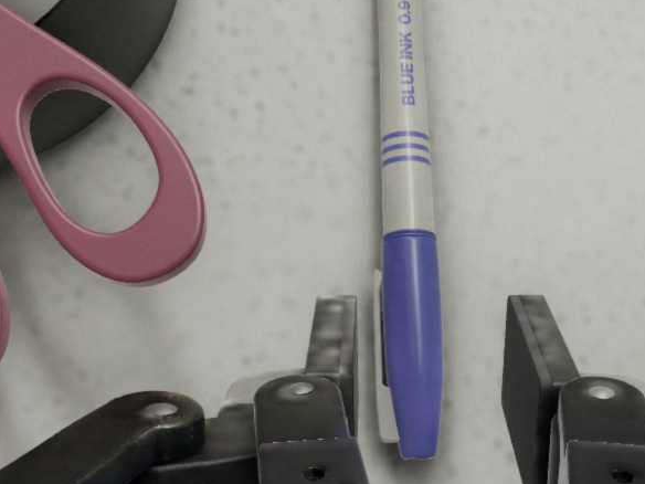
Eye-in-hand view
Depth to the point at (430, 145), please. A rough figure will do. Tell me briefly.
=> About 24 cm from the camera.
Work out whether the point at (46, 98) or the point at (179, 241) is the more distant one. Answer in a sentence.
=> The point at (46, 98) is farther.
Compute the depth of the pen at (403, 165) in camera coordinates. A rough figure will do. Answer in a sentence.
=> I'd say 22 cm.
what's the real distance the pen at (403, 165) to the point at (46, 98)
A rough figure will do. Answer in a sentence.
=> My estimate is 8 cm.
